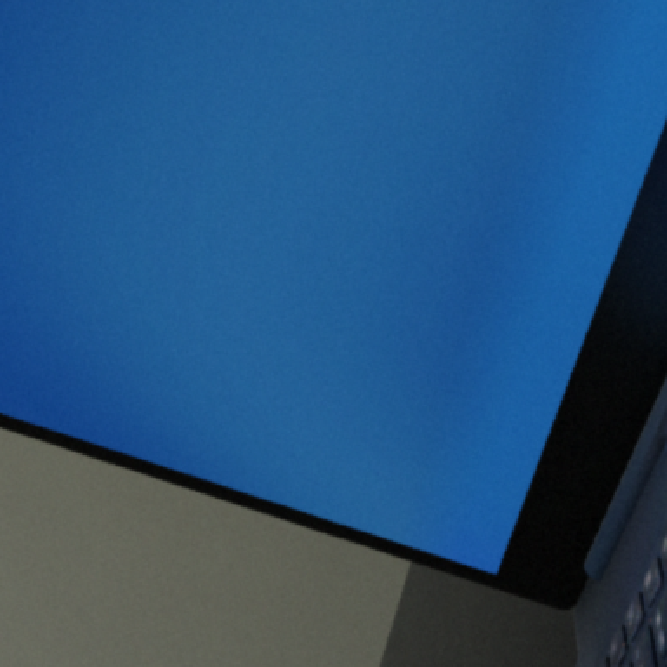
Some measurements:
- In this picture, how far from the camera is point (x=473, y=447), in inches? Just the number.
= 17.7
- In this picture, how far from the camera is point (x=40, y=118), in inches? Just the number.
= 16.4
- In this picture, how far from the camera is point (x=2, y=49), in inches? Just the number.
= 15.9
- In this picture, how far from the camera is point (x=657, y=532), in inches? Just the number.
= 16.4
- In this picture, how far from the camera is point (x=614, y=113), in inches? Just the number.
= 14.2
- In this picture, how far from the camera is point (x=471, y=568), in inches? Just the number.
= 19.2
